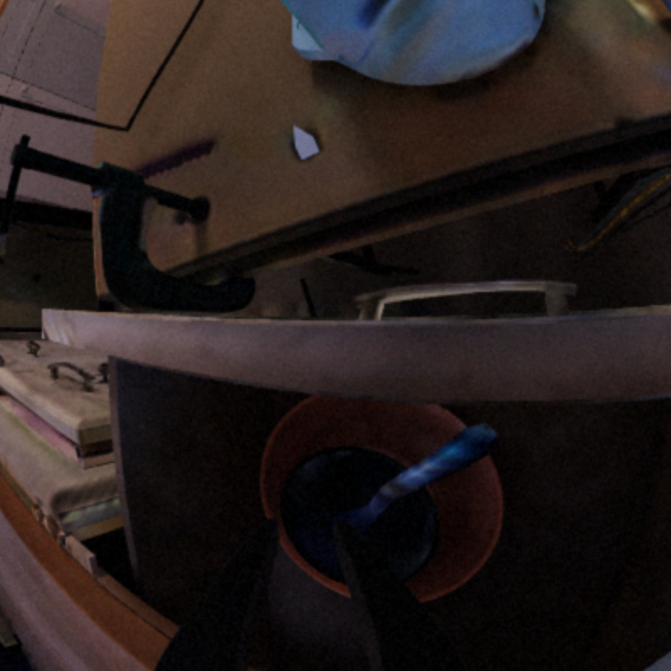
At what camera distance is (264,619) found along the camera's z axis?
13.57 inches

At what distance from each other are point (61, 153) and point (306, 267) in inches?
43.77

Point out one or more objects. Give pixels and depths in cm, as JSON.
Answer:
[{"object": "blue utensil", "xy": [467, 448], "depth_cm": 19.5}]

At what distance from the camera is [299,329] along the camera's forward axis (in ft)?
0.34

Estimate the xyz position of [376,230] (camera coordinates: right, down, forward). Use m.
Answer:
(0.024, -0.060, 0.213)

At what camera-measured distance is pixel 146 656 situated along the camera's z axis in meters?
0.12

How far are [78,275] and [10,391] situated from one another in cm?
113.7

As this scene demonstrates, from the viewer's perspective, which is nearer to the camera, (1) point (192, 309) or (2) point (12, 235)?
(1) point (192, 309)

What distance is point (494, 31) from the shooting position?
4.76 inches

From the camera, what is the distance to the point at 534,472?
24.2 cm

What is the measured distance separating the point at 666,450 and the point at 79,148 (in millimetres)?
1823

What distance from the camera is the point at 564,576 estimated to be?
9.01 inches

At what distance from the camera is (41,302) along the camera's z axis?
44.84 inches

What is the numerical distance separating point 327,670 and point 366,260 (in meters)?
0.81

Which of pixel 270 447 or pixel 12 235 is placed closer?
pixel 270 447

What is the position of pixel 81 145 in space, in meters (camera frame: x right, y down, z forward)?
(-1.062, -0.750, 1.182)

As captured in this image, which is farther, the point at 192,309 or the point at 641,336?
the point at 192,309

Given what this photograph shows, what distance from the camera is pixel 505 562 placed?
0.822 feet
